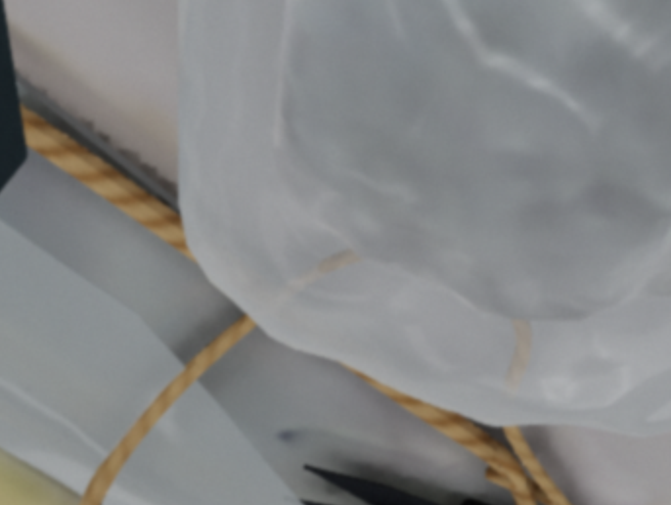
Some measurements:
(1) What's the range from the camera to the spot at <139, 194>, in cm?
Solution: 17.9 cm.
(2) Which one's further back, the spot at <96, 184> or the spot at <36, 484>?
Solution: The spot at <36, 484>.
(3) What distance separates the spot at <16, 118> from the camera, in cm?
Solution: 10.0 cm.
(4) Can you tell how far the spot at <8, 71> is from the camera, in cm?
Solution: 9.7 cm.
(5) Compute the norm of the vector from the spot at <386, 486> to the spot at <8, 71>. (Unit: cm)
Solution: 15.3 cm.
